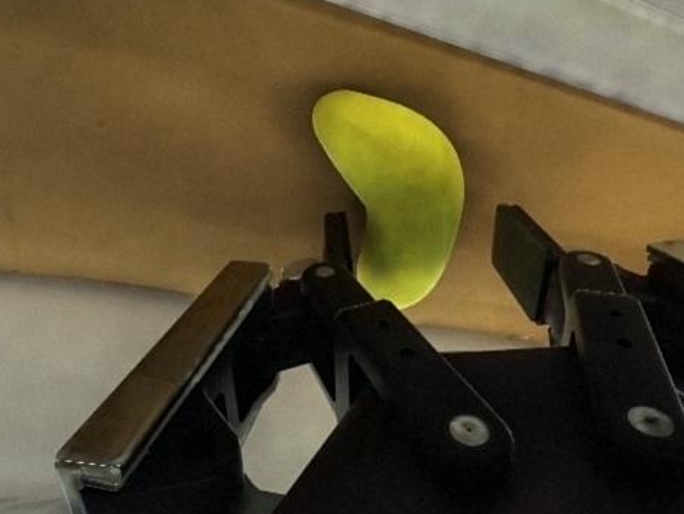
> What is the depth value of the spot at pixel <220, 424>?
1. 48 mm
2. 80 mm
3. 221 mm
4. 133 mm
2
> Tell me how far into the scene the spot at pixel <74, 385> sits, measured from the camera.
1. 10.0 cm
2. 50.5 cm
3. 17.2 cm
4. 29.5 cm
3
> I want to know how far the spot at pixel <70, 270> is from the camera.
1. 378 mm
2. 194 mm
2
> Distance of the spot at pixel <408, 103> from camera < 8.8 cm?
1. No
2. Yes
1
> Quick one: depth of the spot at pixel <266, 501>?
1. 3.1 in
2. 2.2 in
1
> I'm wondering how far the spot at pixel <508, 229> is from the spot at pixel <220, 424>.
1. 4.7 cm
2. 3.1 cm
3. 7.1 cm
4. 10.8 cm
4
